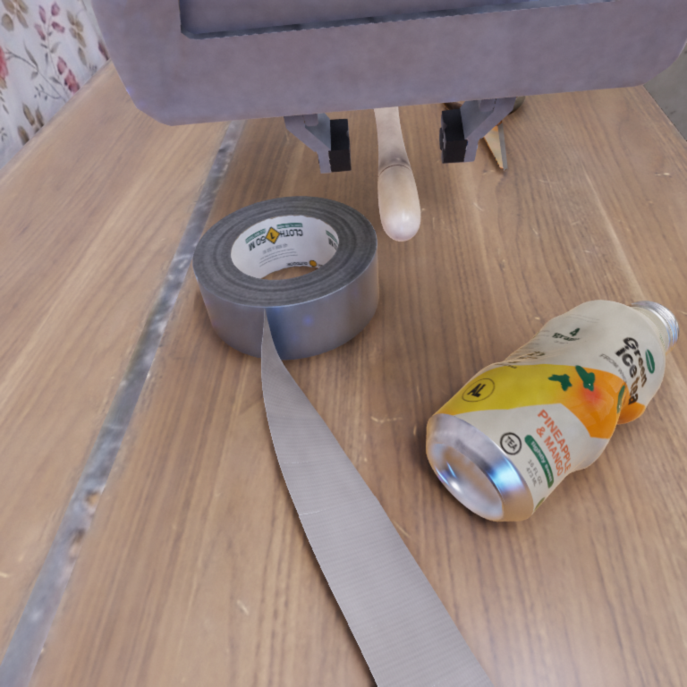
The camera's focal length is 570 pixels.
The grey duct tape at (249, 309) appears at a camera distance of 36.5 centimetres.
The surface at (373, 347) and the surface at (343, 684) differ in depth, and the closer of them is the surface at (343, 684).
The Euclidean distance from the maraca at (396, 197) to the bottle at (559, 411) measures 12.6 centimetres.
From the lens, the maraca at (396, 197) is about 23.8 centimetres away.
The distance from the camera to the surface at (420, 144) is 60.7 centimetres.
